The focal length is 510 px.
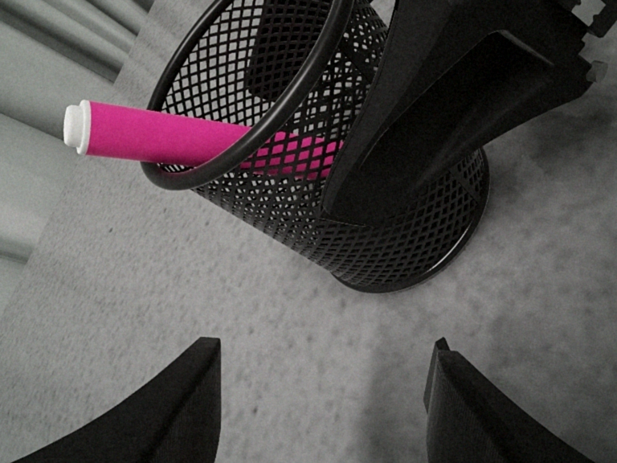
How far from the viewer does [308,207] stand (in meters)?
0.157

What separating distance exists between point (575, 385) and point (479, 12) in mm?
108

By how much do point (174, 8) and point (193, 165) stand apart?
1.611ft

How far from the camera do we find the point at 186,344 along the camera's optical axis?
283mm

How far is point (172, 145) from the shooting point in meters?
0.155

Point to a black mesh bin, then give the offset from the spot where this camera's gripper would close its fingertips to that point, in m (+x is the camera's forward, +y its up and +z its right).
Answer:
[430,239], offset (0.065, 0.031, 0.039)

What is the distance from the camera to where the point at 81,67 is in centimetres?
63.0

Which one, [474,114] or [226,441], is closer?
[474,114]

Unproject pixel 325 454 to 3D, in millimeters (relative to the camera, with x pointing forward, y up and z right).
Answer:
(193, -84, 7)

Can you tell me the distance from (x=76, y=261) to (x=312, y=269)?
0.283 metres

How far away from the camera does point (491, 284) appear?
0.588 feet

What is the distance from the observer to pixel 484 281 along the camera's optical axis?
0.181 meters

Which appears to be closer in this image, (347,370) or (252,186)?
(252,186)

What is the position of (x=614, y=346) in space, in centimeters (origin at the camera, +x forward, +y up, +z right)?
(14.6, -3.3, 8.7)

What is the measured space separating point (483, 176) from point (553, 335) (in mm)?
65

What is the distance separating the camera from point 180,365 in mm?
98

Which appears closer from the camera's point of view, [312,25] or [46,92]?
[312,25]

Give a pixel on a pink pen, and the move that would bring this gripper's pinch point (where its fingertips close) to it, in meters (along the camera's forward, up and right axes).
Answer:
(198, 137), offset (0.041, 0.063, -0.038)

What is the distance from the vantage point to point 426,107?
0.441 ft
